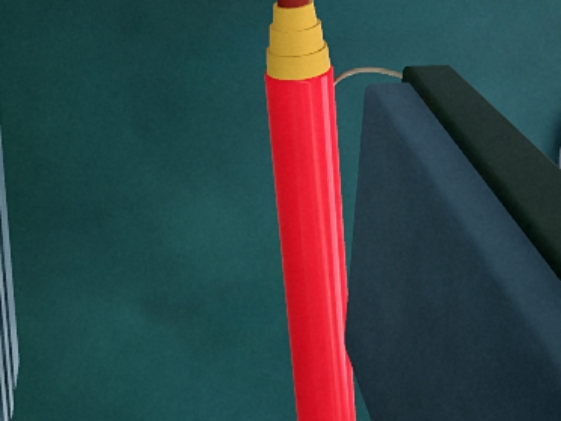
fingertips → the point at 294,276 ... 6 cm
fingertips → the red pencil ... 5 cm
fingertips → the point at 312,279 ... 6 cm
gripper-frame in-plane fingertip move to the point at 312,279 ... right by 2 cm, then down by 3 cm
